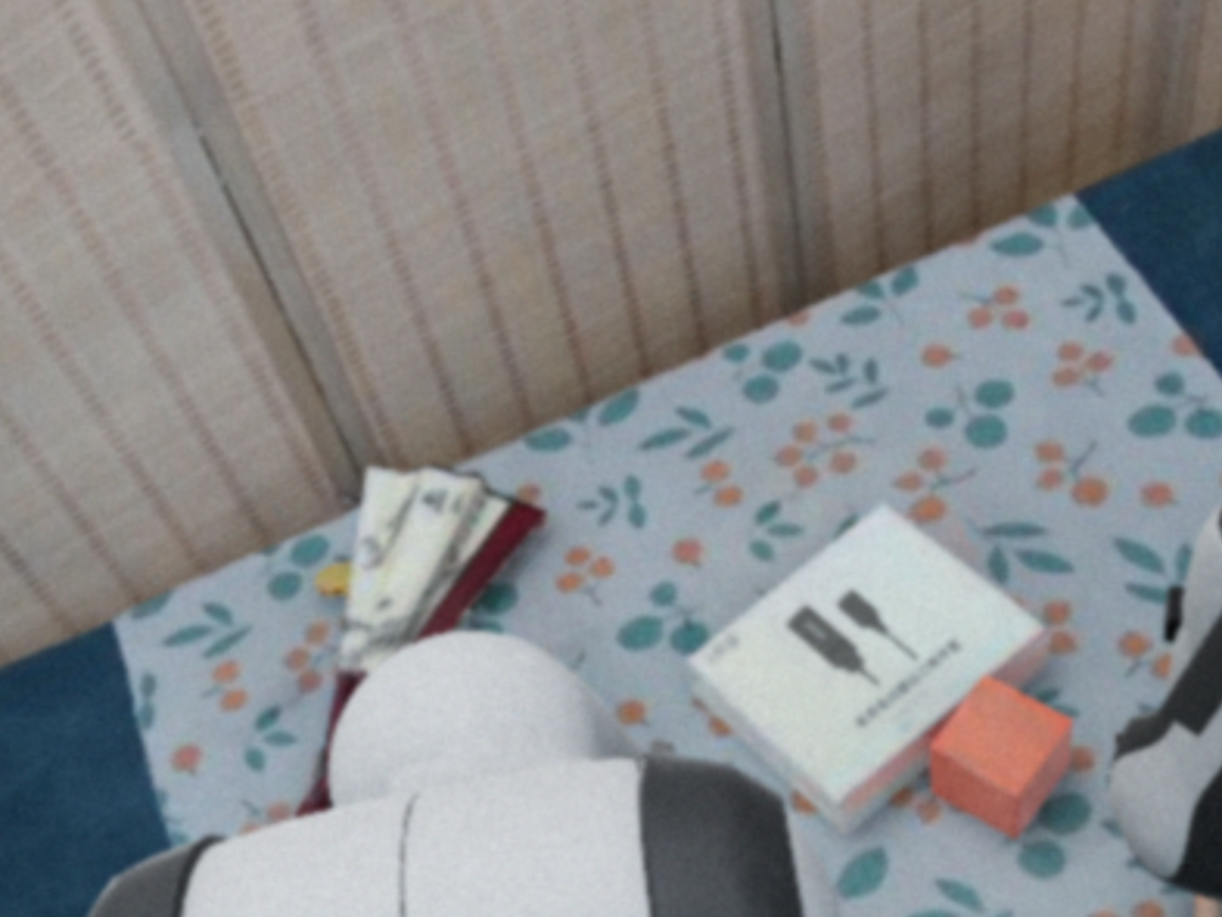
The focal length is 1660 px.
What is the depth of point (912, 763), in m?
1.172
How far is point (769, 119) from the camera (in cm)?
152.1
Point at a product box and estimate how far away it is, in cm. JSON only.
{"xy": [757, 744], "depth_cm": 121.5}
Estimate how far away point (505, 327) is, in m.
1.576
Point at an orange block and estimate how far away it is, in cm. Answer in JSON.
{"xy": [993, 781], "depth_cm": 110.4}
